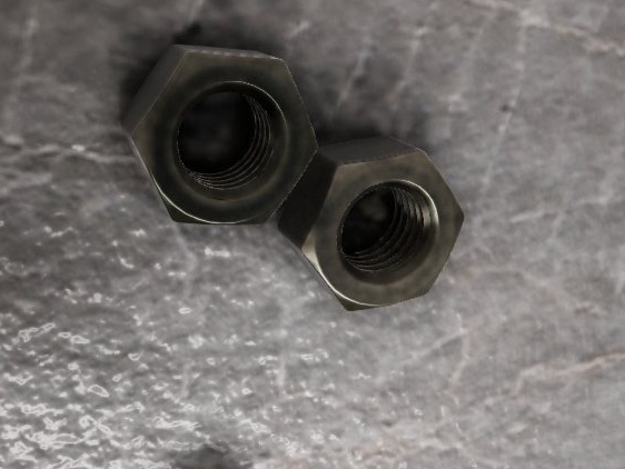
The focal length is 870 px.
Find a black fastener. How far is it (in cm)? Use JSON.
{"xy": [263, 170], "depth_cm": 10.9}
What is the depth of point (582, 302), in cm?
14.2
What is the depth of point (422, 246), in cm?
11.9
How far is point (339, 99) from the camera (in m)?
0.12
